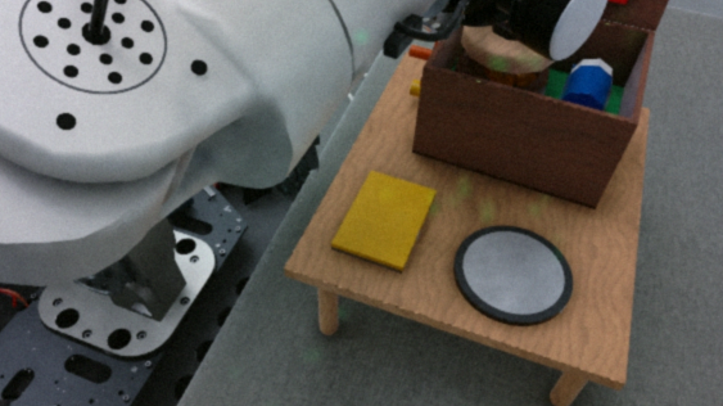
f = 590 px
Estimate how far from the lens the yellow rectangular block at (396, 230) is. (Unit: millimetres) 380 mm.
which is nearer, pixel (358, 43) or pixel (656, 17) Pixel (358, 43).
Please estimate how far the yellow rectangular block at (396, 230) lies from the mirror at (498, 287). (Unit: millimetres) 73 mm.
which of pixel (459, 305) and pixel (81, 252) does the camera see from farther away Pixel (459, 305).
Does pixel (364, 332) appear deeper in the image than the mirror at (498, 287)? Write 1 for yes and 0 for no. 1
